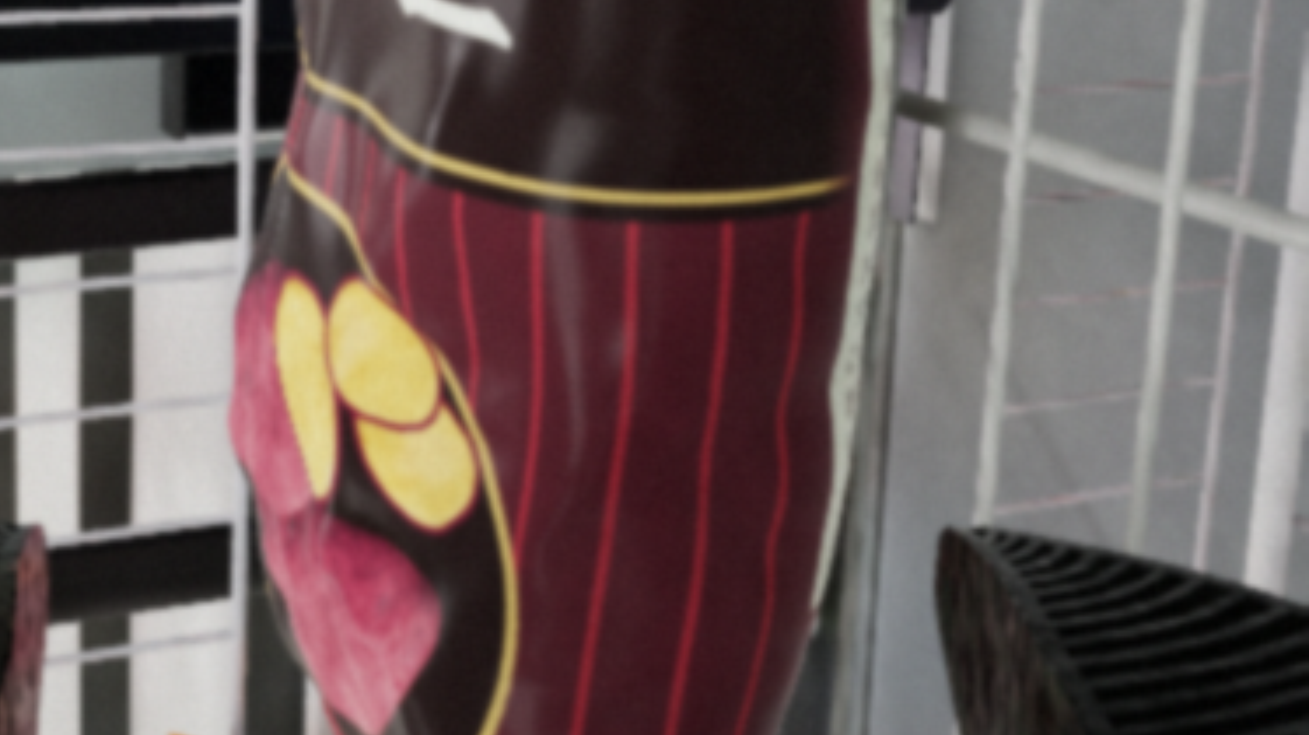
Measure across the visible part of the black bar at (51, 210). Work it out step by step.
Actual size ≈ 6.4 cm
Opposite edges: (49, 178), (54, 258)
Size in pixels = sqrt((54 - 49)^2 + (258 - 178)^2) = 80 px
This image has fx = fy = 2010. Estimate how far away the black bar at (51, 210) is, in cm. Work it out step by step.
Depth = focal length * actual size / size in pixels = 2010 * 6.4 / 80 = 160.8 cm
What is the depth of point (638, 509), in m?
0.21
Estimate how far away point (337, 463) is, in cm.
23.7
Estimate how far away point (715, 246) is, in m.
0.20
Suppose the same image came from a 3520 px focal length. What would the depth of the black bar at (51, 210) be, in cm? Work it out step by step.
Depth = focal length * actual size / size in pixels = 3520 * 6.4 / 80 = 281.6 cm
